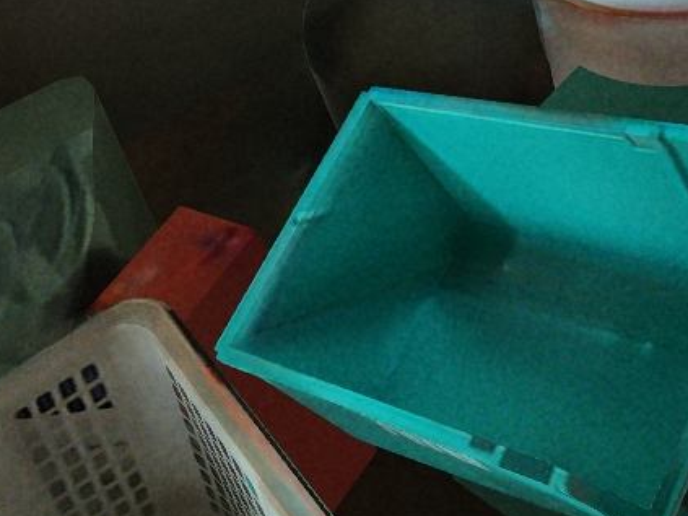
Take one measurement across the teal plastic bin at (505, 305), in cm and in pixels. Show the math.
Real size ≈ 18.1 cm
Edge pixels: (436, 468), (570, 111)
Size in the image = √((570 - 436)² + (468 - 111)²) = 381 px
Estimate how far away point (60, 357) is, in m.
0.63
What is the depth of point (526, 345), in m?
0.64
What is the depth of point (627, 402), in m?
0.59
